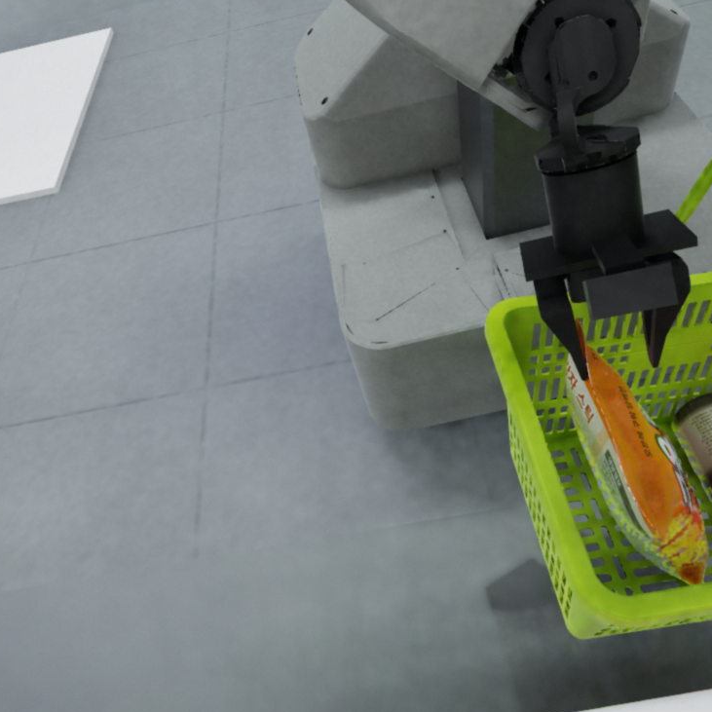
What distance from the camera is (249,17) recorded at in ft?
5.675

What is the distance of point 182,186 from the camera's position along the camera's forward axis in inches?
51.75

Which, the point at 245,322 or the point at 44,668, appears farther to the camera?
the point at 245,322

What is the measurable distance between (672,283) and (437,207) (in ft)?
1.585

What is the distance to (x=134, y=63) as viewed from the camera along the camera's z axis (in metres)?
1.691

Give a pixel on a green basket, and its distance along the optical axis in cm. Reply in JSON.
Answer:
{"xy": [583, 591], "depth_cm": 35.4}

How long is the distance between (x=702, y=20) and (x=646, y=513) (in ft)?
4.509

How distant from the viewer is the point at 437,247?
732 millimetres

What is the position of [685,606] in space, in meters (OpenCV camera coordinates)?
(0.185, 0.140, 0.344)

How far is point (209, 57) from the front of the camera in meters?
1.631

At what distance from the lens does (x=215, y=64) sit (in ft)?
5.259

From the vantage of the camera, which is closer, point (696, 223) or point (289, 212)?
point (696, 223)

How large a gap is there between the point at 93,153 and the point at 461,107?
42.66 inches

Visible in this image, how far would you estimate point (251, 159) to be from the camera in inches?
52.20

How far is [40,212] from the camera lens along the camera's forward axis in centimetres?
135.6

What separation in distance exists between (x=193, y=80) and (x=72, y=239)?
579 millimetres

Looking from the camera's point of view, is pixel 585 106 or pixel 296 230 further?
pixel 296 230

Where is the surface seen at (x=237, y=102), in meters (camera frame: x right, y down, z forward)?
(-0.285, -0.609, 1.473)

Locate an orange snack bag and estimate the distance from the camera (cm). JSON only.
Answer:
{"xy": [600, 414], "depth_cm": 43.6}
